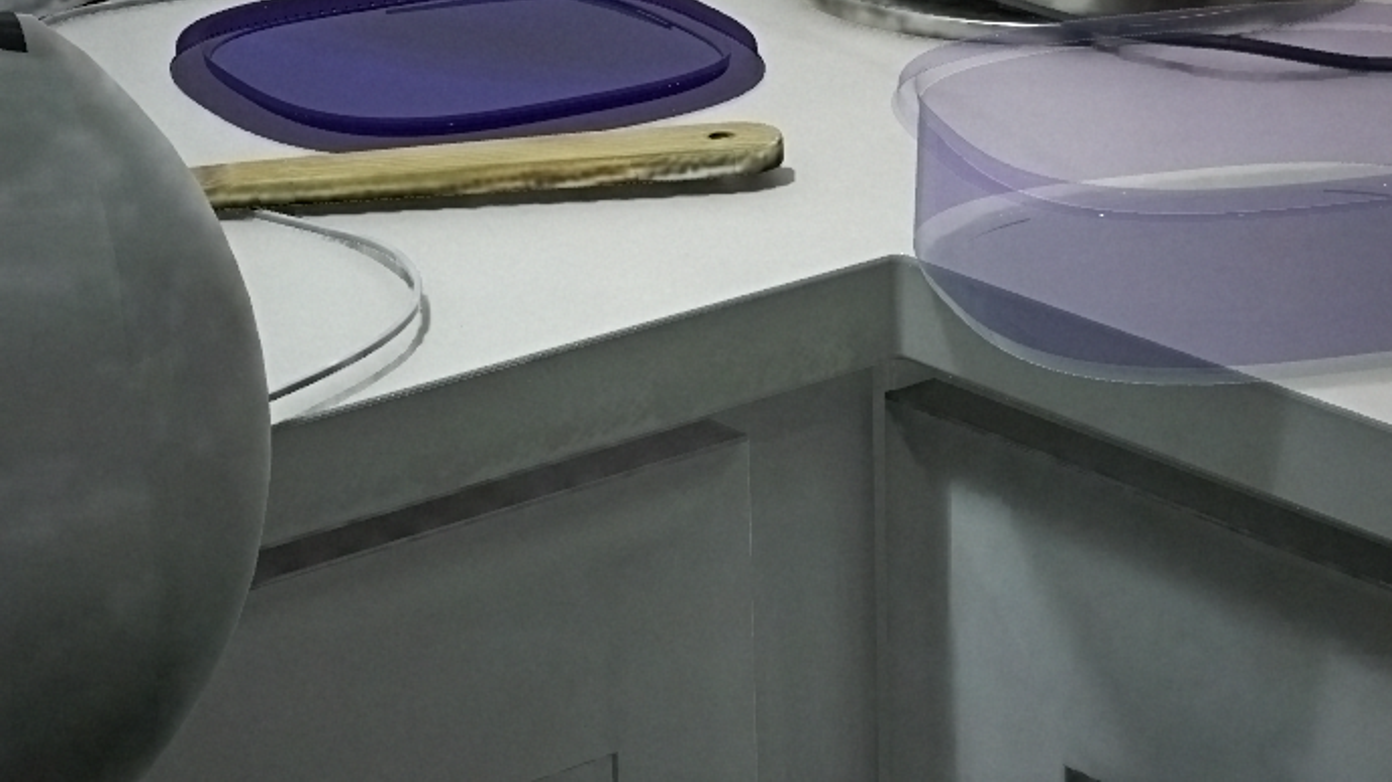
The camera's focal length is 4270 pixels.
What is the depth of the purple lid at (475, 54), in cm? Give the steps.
Real size ≈ 18.0 cm
Edges: (173, 80), (749, 31)
Apparent size = √((749 − 173)² + (80 − 31)²) = 578 px
Distance from the camera = focal length × real size / apparent size = 4270 × 18.0 / 578 = 133.0 cm
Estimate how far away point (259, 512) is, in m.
0.500
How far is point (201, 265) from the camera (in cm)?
48.8
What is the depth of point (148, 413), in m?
0.471
